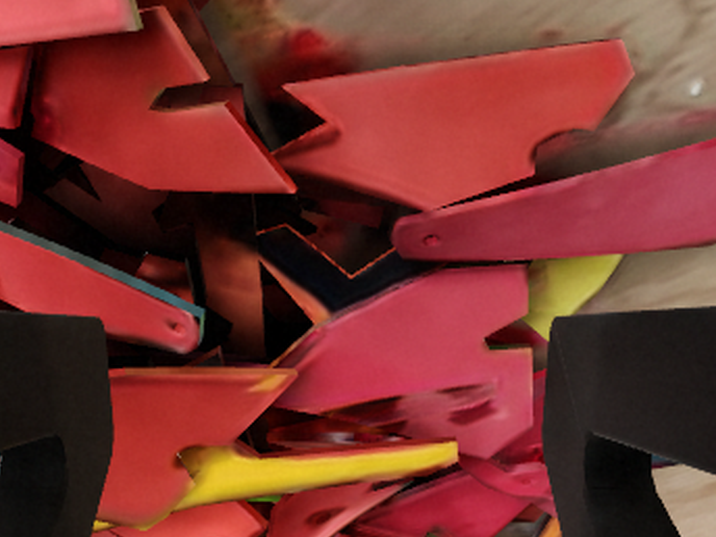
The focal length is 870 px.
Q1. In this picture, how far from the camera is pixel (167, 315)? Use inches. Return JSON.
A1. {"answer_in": 5.0}

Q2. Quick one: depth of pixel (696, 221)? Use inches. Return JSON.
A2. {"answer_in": 6.1}

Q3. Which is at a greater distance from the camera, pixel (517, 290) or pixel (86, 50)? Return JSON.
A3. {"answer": "pixel (517, 290)"}

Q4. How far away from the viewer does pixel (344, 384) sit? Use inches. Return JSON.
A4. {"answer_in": 6.4}

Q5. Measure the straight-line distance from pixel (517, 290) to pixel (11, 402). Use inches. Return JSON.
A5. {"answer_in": 4.3}

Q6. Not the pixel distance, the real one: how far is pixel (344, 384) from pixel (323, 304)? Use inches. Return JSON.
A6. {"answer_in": 0.6}

